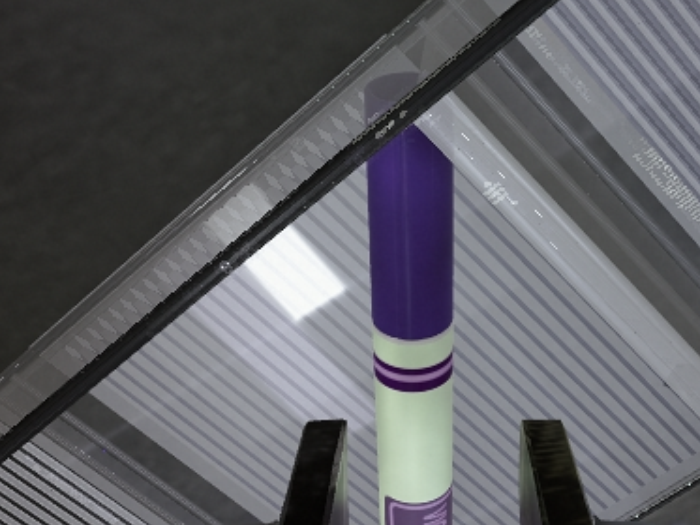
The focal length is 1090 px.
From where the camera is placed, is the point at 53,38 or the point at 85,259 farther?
the point at 85,259

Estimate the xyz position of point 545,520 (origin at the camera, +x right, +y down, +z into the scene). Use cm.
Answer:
(2.5, 3.3, 13.8)

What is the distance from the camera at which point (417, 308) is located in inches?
7.38

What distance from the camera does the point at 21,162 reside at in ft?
0.648

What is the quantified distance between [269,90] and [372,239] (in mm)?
31

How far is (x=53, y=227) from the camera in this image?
20.4cm

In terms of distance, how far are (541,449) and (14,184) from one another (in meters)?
0.105

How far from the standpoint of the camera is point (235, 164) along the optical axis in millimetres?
196

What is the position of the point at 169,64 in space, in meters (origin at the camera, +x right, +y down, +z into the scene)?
(-0.030, -0.033, 0.187)

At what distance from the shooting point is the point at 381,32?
0.182 m

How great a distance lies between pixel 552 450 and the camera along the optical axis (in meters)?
0.157

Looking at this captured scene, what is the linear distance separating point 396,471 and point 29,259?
0.079 m

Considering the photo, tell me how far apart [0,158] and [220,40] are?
46 mm

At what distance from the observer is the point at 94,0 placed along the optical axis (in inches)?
7.15

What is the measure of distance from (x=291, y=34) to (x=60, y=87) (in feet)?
0.133

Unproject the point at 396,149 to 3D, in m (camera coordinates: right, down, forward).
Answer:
(0.007, -0.018, 0.173)

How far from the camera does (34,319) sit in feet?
0.705

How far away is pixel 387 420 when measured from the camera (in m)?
0.203

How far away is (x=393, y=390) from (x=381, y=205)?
38 mm
